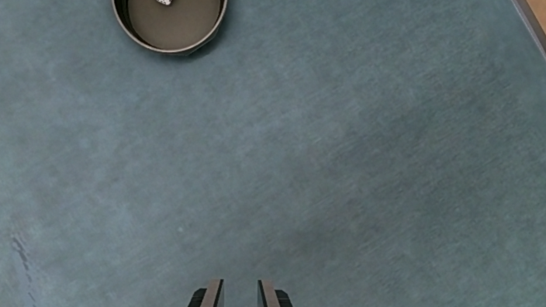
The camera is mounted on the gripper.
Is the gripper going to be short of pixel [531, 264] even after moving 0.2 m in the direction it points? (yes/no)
no
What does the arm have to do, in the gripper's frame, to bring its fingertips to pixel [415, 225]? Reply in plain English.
The hand-frame displacement from the fingertips to pixel [415, 225] is 0.137 m right, 0.024 m up and 0.091 m forward.
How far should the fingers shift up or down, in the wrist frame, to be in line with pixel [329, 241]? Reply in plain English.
In the eye-in-hand camera, the up/down gap between the gripper's aim and pixel [329, 241] is 0.011 m up.
